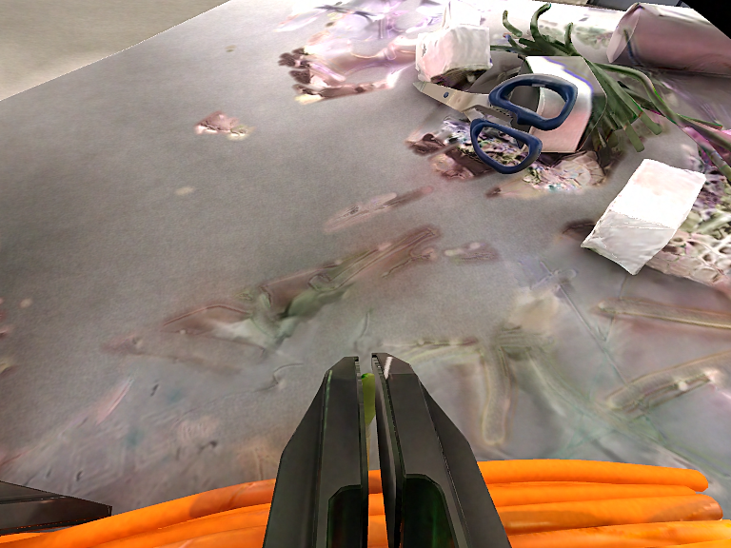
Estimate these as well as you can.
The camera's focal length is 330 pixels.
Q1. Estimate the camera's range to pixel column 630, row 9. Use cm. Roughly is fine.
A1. About 38 centimeters.

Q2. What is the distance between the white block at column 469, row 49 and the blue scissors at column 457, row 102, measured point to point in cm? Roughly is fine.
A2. About 5 centimeters.

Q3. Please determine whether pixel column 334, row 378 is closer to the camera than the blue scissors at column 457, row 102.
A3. Yes.

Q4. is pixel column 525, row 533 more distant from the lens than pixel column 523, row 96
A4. No.

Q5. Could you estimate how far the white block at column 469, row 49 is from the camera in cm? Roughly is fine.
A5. About 32 centimeters.

